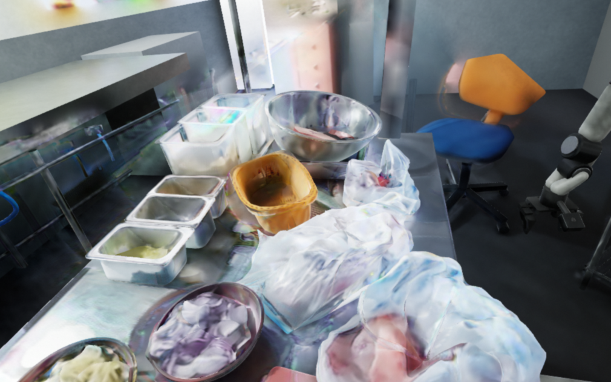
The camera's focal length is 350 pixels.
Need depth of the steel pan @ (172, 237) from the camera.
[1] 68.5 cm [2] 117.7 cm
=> 1
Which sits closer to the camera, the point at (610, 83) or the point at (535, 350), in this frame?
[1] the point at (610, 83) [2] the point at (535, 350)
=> 2
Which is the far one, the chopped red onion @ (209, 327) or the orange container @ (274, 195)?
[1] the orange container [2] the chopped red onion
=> 1
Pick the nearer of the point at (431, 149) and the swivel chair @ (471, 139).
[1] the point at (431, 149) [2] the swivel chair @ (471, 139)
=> 1
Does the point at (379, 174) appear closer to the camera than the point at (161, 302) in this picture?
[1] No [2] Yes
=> 1
